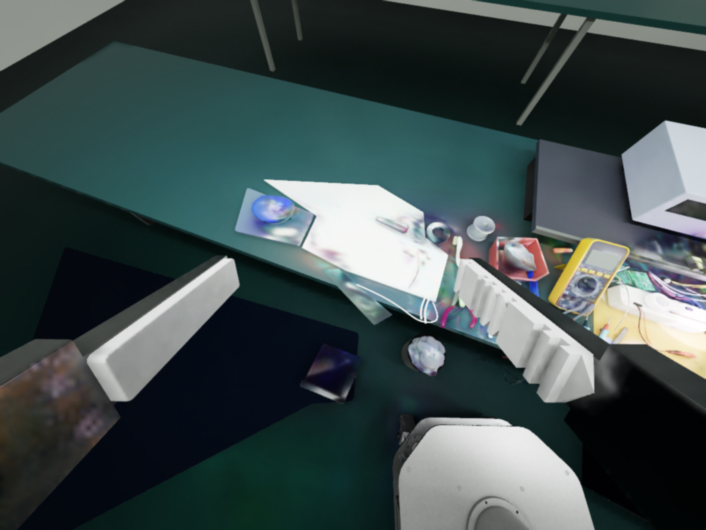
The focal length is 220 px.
I'd like to know the distance between the spot at [442, 299] and the yellow multimeter seen at [570, 291].
308 millimetres.
I'd like to know the distance between the white elongated gadget seen at [660, 300] and the dark box seen at [320, 378].
1137 millimetres.
I'd like to know the distance between the spot at [318, 375] and the spot at [485, 519].
721 millimetres.
I'd like to know the distance between the spot at [223, 199] and the spot at [591, 327].
1115 millimetres.
I'd like to know the distance between the spot at [32, 136] and the spot at [334, 506].
1906 millimetres.
please estimate depth for the white elongated gadget seen at [660, 300]
548 millimetres.
What depth would a depth sensor at the camera report for the dark box seen at [320, 378]?
1070 millimetres.
